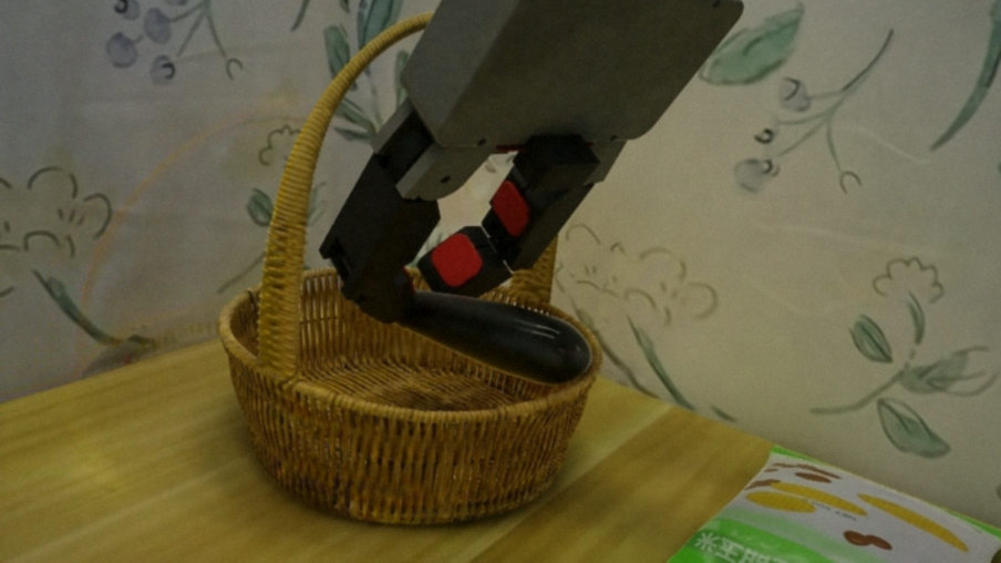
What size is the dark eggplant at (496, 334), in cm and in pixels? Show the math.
Actual size ≈ 12.6 cm
Opposite edges: (412, 309), (589, 363)
Size in the image = √((589 − 412)² + (363 − 309)²) = 185 px
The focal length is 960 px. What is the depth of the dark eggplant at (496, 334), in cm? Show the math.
Distance from the camera = focal length × actual size ÷ size in the image = 960 × 12.6 ÷ 185 = 65.4 cm
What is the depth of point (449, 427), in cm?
54.3
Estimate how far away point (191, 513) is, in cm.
55.3
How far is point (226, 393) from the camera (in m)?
0.70
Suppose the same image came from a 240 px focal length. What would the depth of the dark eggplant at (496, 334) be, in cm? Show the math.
Distance from the camera = focal length × actual size ÷ size in the image = 240 × 12.6 ÷ 185 = 16.3 cm
